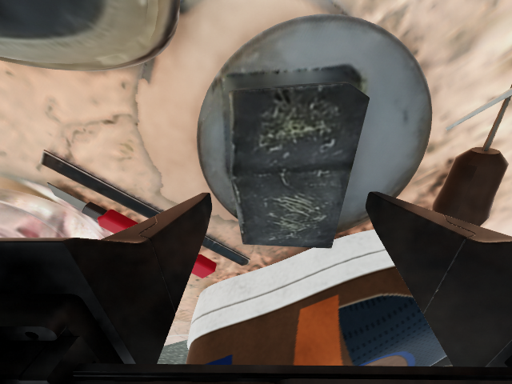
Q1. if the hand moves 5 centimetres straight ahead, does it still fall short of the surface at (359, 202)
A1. No

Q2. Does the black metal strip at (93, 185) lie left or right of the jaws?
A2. left

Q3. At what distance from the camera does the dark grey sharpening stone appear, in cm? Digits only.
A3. 11.7

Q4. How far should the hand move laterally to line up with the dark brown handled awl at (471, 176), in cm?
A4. right by 10.3

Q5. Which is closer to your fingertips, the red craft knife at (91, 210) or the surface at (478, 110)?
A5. surface at (478, 110)

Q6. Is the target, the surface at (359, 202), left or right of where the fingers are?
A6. right

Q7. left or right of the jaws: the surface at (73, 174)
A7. left

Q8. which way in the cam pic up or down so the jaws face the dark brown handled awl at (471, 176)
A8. up

